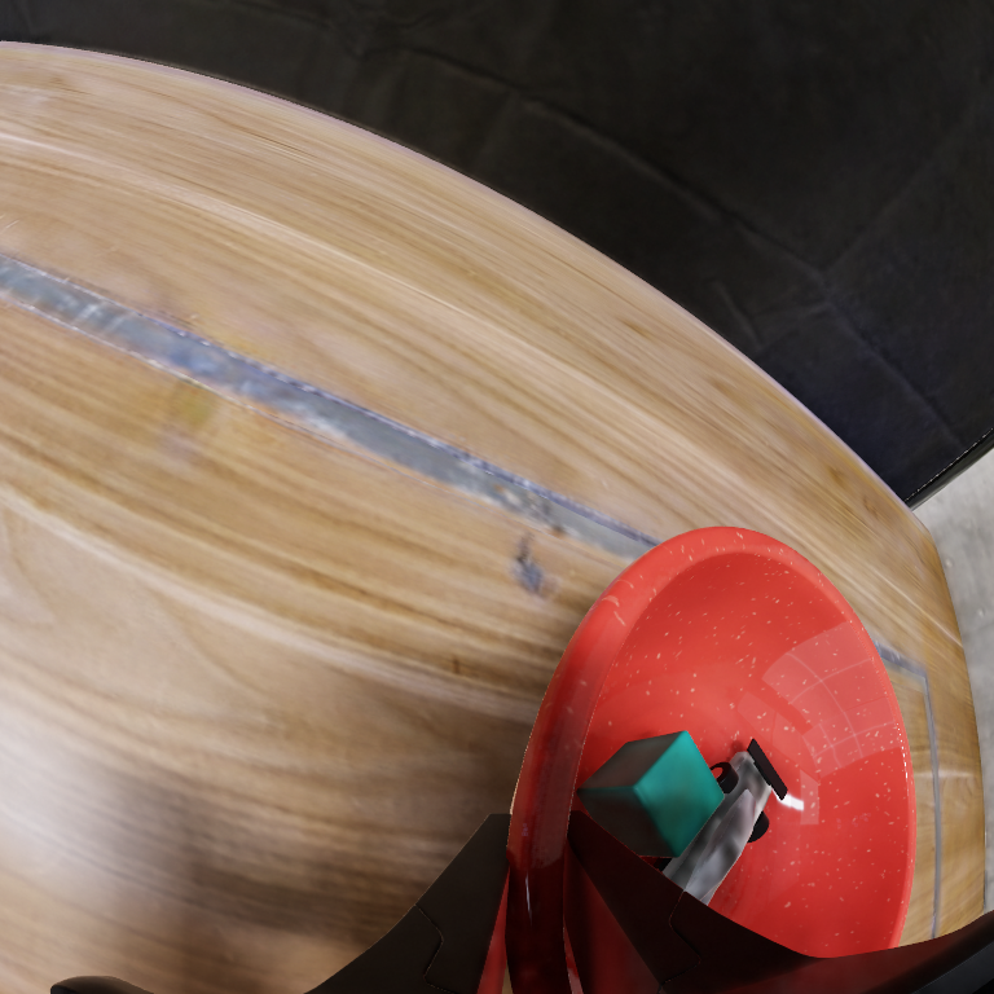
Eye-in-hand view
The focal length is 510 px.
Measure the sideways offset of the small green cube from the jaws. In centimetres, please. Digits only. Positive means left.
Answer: -3.7
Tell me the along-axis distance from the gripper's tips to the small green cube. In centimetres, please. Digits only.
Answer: 2.5
